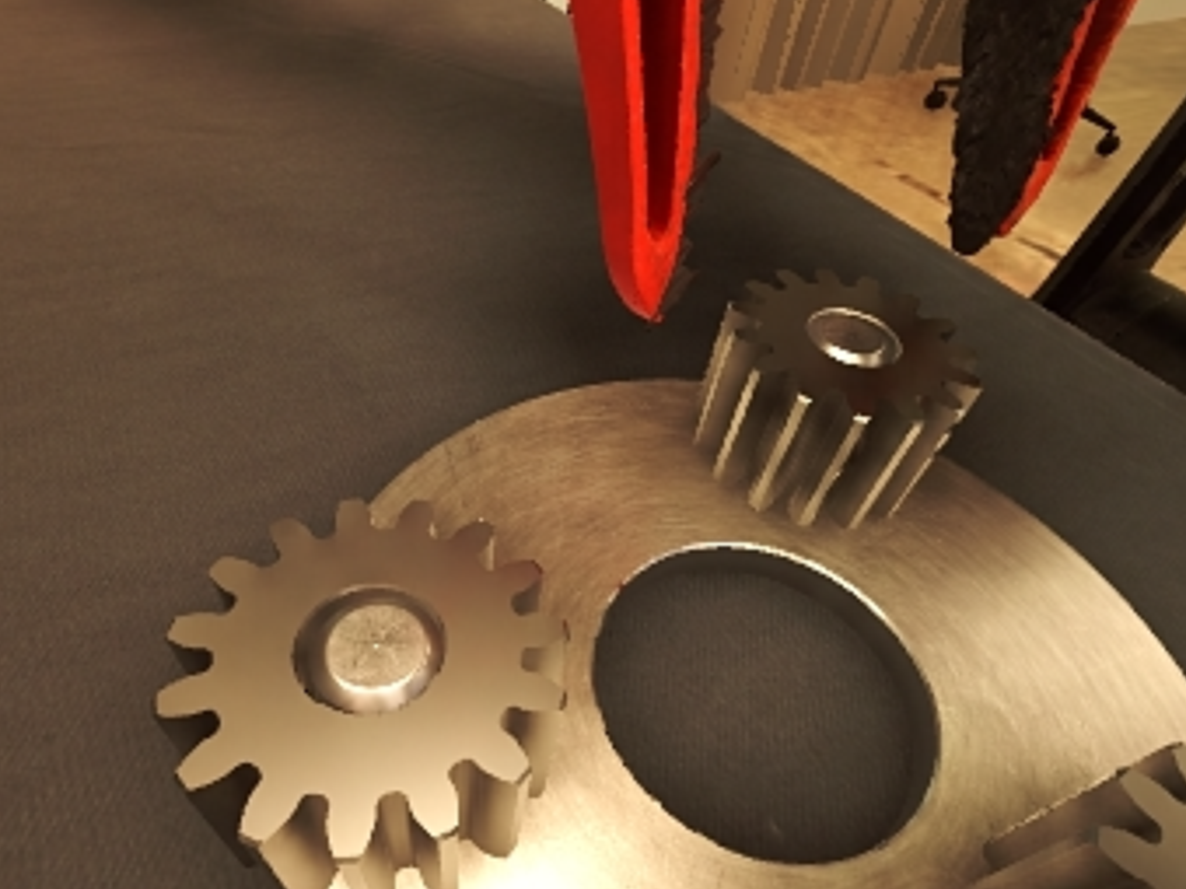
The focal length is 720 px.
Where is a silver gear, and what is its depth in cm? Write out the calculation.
Pixel: (764, 414)
Edges: (721, 322), (926, 466)
Size in pixels = √((926 - 721)² + (466 - 322)²) = 251 px
True size ≈ 4.2 cm
Distance = focal length × true size / size in pixels = 720 × 4.2 / 251 = 12.0 cm
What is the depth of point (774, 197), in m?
0.226
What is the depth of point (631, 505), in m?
0.126
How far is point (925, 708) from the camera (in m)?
0.108
